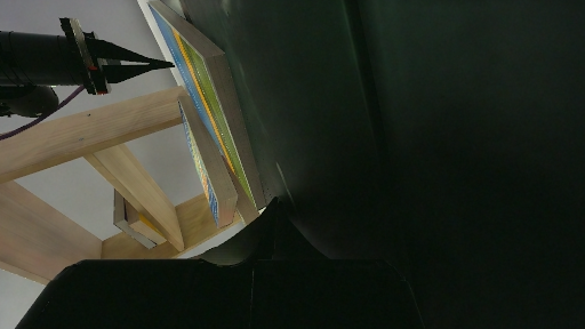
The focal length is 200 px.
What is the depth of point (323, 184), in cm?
6.5
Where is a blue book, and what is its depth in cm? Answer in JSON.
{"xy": [226, 194], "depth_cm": 26.9}
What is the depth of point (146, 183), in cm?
55.5
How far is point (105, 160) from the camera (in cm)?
38.8
